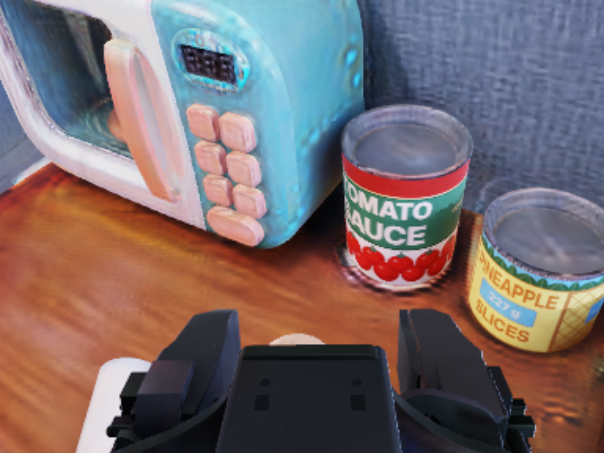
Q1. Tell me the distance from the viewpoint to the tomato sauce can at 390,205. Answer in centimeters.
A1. 28.6 centimeters

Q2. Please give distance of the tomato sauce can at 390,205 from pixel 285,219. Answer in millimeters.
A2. 61 millimeters

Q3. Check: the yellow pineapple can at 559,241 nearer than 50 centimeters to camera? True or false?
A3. true

